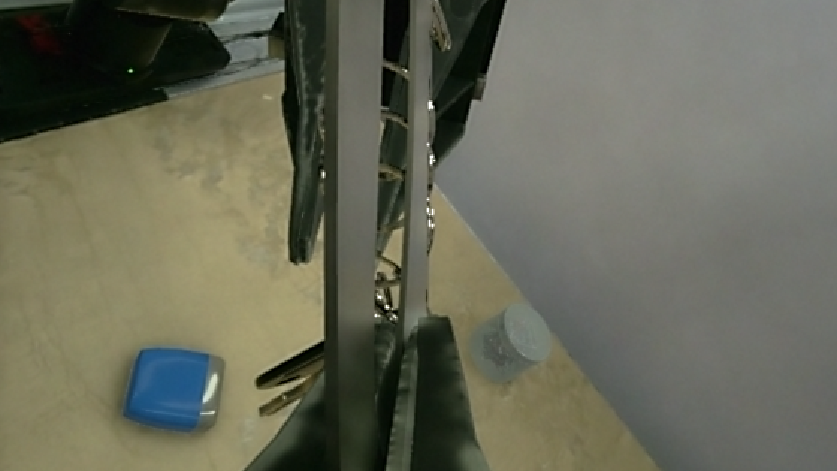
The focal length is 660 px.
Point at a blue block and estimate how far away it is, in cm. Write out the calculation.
Pixel: (159, 379)
Edge pixels: (166, 430), (181, 348)
Span in the image = sqrt((181 - 166)^2 + (430 - 348)^2) = 83 px
Real span: about 4.8 cm
Distance from the camera = focal length * real span / span in the image = 660 * 4.8 / 83 = 38.2 cm
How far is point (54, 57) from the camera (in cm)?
46.6
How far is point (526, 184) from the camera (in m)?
0.712
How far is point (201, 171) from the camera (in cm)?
52.0
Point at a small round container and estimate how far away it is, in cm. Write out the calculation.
Pixel: (499, 359)
Edge pixels: (479, 325), (510, 379)
Span in the image = sqrt((510 - 479)^2 + (379 - 325)^2) = 62 px
Real span: about 5.6 cm
Distance from the camera = focal length * real span / span in the image = 660 * 5.6 / 62 = 59.6 cm
